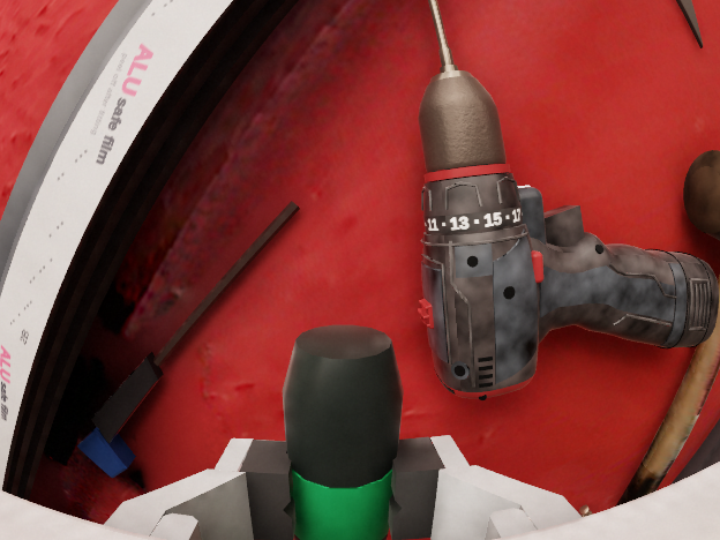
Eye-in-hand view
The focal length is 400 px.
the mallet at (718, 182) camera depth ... 6.3 inches.
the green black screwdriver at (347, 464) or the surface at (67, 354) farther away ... The surface at (67, 354).
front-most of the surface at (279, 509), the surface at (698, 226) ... The surface at (279, 509).
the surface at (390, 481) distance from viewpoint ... 2.9 inches.
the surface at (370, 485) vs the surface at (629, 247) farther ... The surface at (629, 247).
